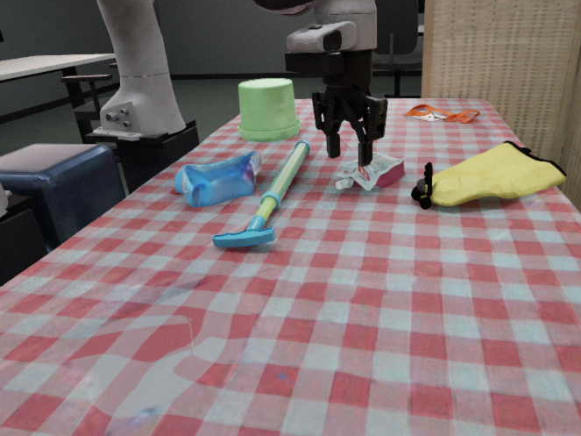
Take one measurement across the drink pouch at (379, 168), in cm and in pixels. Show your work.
True span ≈ 11.7 cm
Edges: (337, 176), (404, 165)
Apparent span = √((404 - 337)² + (176 - 165)²) = 68 px
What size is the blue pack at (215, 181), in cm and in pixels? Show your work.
True span ≈ 14.5 cm
Edges: (176, 189), (258, 173)
Apparent span = √((258 - 176)² + (189 - 173)²) = 84 px
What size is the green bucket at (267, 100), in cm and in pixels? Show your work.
True span ≈ 12.8 cm
Edges: (240, 110), (295, 110)
Apparent span = 295 - 240 = 55 px
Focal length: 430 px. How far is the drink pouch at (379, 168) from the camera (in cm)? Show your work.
Distance from the camera = focal length × true span / apparent span = 430 × 11.7 / 68 = 74.0 cm
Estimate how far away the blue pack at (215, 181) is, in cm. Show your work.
Distance from the camera = focal length × true span / apparent span = 430 × 14.5 / 84 = 74.2 cm
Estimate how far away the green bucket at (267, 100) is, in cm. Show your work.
Distance from the camera = focal length × true span / apparent span = 430 × 12.8 / 55 = 100.1 cm
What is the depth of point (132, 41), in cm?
95.0
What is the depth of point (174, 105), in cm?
106.2
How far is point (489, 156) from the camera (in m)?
0.78
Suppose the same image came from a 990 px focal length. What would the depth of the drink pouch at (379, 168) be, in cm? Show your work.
Distance from the camera = focal length × true span / apparent span = 990 × 11.7 / 68 = 170.3 cm
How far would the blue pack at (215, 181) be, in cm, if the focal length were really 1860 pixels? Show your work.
Distance from the camera = focal length × true span / apparent span = 1860 × 14.5 / 84 = 321.1 cm
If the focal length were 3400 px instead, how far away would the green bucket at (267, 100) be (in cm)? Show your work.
Distance from the camera = focal length × true span / apparent span = 3400 × 12.8 / 55 = 791.3 cm
